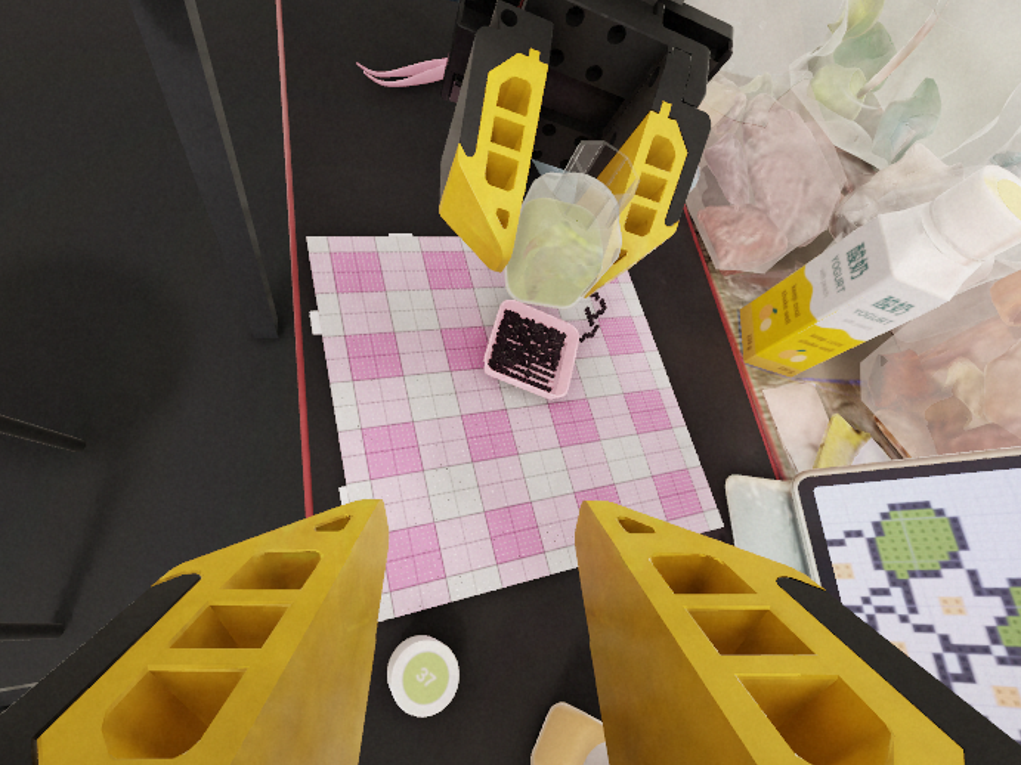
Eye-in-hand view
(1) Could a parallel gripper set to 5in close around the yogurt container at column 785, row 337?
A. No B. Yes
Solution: B
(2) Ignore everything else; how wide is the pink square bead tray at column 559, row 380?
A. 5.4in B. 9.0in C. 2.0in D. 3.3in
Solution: C
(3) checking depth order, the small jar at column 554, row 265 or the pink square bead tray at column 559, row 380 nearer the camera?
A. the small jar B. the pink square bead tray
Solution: A
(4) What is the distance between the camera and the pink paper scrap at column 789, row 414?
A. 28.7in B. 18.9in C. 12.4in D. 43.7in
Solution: C
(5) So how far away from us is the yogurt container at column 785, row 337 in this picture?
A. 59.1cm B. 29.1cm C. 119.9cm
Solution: B
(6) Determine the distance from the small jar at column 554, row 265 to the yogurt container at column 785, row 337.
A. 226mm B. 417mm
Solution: A
